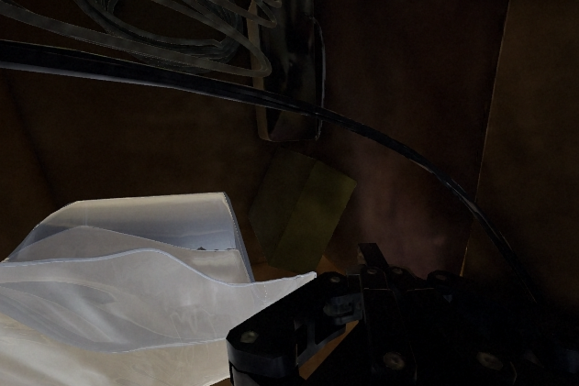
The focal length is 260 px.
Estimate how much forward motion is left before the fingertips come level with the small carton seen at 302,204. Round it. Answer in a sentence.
The forward distance from the fingertips along the tool axis to the small carton is 0.03 m.
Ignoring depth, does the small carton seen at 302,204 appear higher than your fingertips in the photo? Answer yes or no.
Yes.
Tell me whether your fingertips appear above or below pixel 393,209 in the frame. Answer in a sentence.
In the frame, the fingertips are below pixel 393,209.
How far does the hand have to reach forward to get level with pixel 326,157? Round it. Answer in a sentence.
Along the tool axis, pixel 326,157 sits beyond the tool tip by 0.10 m.
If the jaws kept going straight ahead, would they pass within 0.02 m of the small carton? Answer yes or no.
No.
